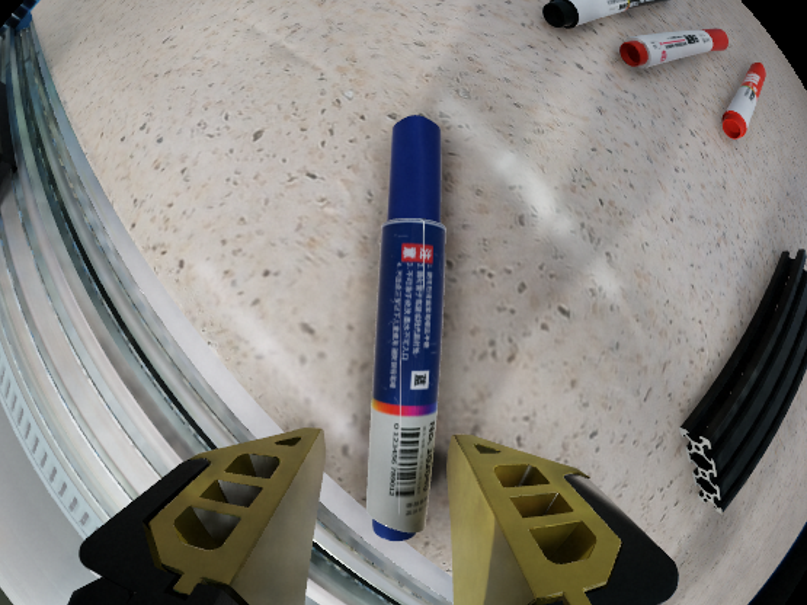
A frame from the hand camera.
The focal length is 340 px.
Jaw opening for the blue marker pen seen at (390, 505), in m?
0.018 m
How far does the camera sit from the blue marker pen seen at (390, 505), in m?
0.088 m
